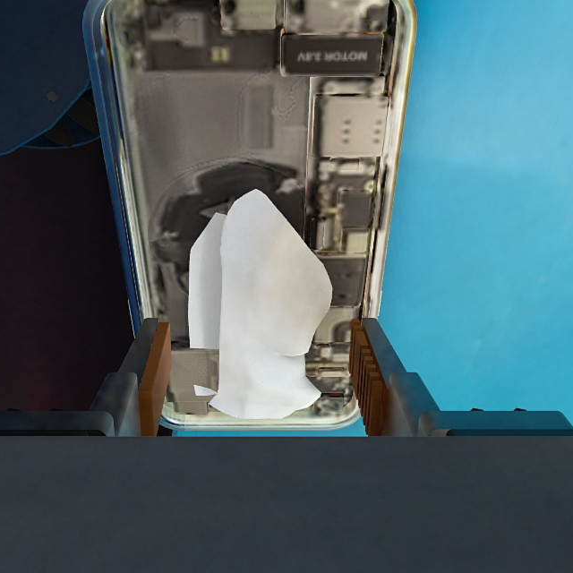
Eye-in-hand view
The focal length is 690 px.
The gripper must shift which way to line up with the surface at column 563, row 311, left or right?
right

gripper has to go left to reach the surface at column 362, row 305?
no

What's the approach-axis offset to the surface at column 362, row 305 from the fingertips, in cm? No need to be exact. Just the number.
2

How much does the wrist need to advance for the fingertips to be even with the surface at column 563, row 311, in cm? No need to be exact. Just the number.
2

